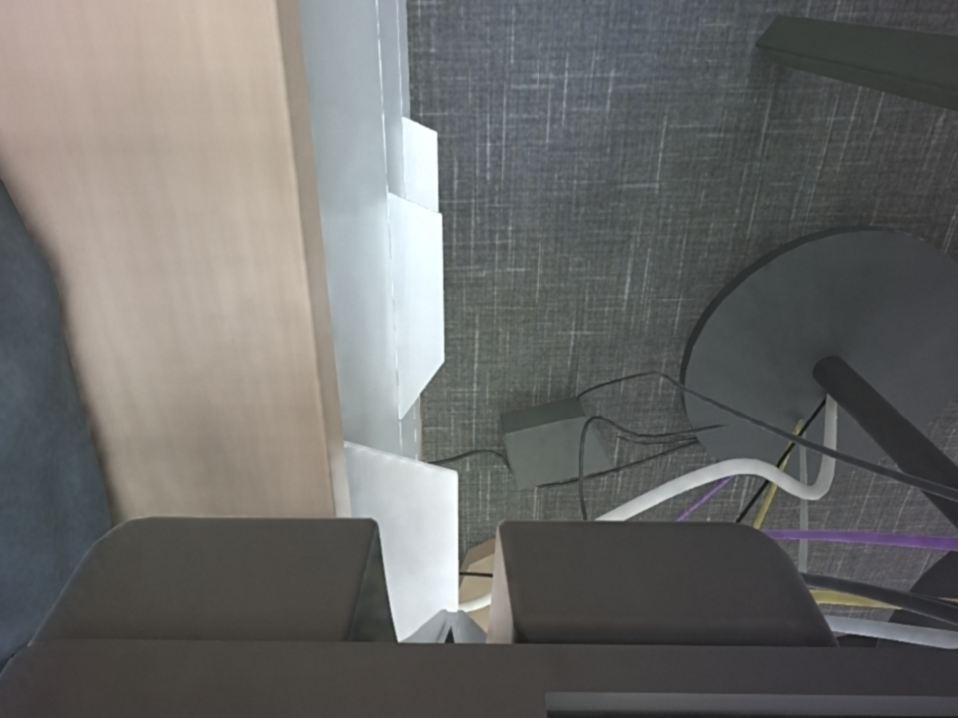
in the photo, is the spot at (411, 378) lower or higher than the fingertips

Higher

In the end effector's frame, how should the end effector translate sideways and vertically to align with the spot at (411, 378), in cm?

2.3 to the left and 5.6 down

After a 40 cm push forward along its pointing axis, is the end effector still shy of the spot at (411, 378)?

No

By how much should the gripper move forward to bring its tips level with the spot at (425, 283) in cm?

20.2

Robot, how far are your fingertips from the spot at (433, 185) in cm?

39.4

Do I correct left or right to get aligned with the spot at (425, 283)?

left

